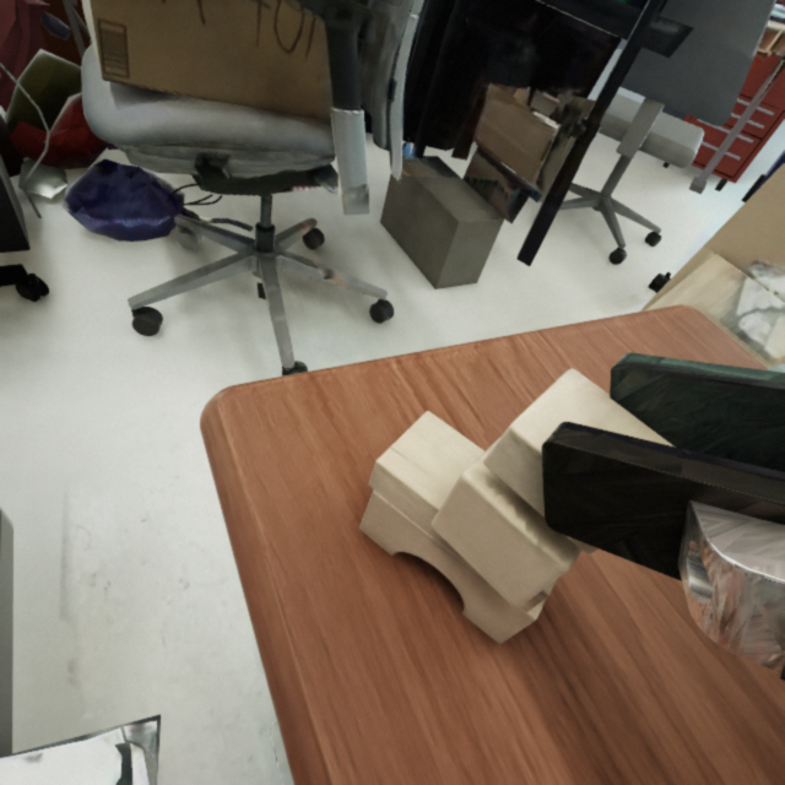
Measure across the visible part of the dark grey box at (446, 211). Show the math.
Real span: about 30.6 cm
Edge pixels: (406, 253), (471, 187)
Apparent span = sqrt((471 - 406)^2 + (253 - 187)^2) = 93 px
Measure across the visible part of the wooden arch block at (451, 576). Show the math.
Real span: about 6.2 cm
Edge pixels: (361, 519), (528, 625)
Apparent span = sqrt((528 - 361)^2 + (625 - 519)^2) = 198 px
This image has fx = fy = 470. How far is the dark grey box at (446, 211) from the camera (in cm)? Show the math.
Distance from the camera = focal length * real span / apparent span = 470 * 30.6 / 93 = 154.6 cm
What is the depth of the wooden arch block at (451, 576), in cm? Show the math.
Distance from the camera = focal length * real span / apparent span = 470 * 6.2 / 198 = 14.7 cm
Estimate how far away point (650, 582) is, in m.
0.186
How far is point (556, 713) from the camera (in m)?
0.148
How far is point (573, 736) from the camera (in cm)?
14.4
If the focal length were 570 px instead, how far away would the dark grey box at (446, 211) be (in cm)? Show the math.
Distance from the camera = focal length * real span / apparent span = 570 * 30.6 / 93 = 187.5 cm
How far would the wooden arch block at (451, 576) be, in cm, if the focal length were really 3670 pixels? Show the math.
Distance from the camera = focal length * real span / apparent span = 3670 * 6.2 / 198 = 114.9 cm
